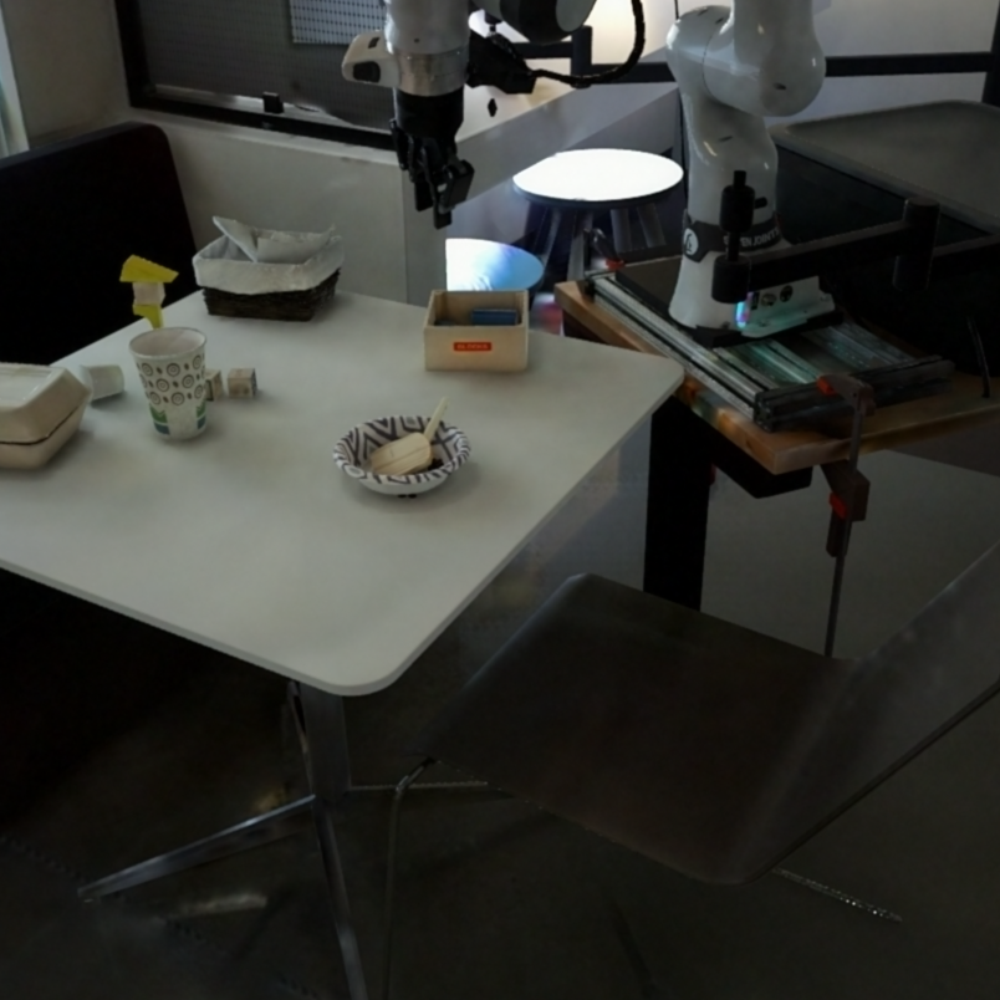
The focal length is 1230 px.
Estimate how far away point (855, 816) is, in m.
1.896
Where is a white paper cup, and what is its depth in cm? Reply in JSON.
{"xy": [177, 416], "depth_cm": 143.8}
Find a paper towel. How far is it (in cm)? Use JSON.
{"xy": [291, 254], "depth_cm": 171.9}
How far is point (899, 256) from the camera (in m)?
1.307
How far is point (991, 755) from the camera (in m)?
2.002
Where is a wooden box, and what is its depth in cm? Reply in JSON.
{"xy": [483, 341], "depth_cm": 158.5}
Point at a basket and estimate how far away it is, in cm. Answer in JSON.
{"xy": [226, 270], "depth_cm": 173.2}
